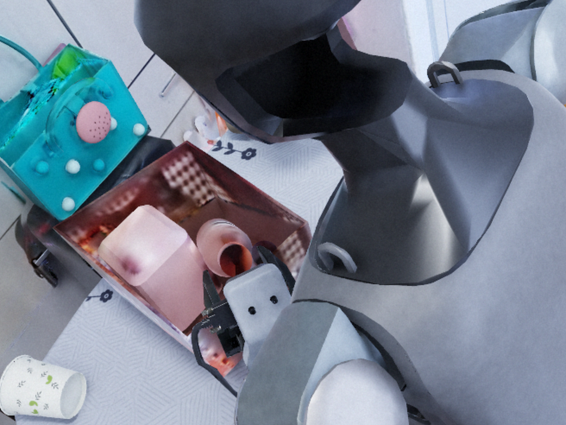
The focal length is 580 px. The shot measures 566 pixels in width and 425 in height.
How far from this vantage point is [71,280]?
1443mm

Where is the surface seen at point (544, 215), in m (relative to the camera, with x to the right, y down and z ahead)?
(0.143, 0.001, 0.332)

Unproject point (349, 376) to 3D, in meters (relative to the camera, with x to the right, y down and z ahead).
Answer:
(0.032, 0.081, 0.293)

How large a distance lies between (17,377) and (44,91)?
72.4cm

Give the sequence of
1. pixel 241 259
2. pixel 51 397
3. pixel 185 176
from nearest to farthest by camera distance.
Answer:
pixel 241 259 < pixel 51 397 < pixel 185 176

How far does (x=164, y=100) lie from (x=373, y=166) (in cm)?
137.3

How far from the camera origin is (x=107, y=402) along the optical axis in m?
0.687

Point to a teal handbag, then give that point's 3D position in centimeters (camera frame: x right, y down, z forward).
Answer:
(41,119), at (-52.0, -20.0, 120.6)

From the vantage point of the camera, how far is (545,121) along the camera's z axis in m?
0.341

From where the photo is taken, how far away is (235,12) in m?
0.225

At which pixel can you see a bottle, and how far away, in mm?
[230,259], 596 mm

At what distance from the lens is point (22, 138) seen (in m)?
1.177

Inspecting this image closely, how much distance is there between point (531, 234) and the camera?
12.74 inches

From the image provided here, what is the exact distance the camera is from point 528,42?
39.0 cm

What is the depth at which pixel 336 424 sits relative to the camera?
0.281 meters

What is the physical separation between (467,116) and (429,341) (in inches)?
4.70

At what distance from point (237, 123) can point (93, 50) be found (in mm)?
1176

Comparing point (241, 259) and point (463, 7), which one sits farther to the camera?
point (463, 7)

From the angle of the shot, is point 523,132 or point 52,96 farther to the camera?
point 52,96

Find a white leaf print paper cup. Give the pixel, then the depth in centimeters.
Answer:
(39, 381), 66.0 centimeters
